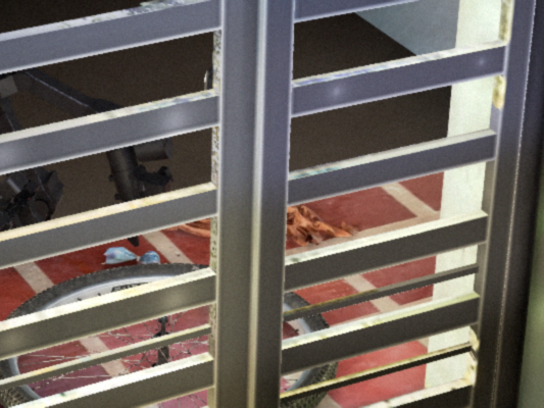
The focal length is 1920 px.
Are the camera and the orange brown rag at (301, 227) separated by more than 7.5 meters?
No.

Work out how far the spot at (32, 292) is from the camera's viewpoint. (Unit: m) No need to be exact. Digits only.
3.8

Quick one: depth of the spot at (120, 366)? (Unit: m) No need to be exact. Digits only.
3.6

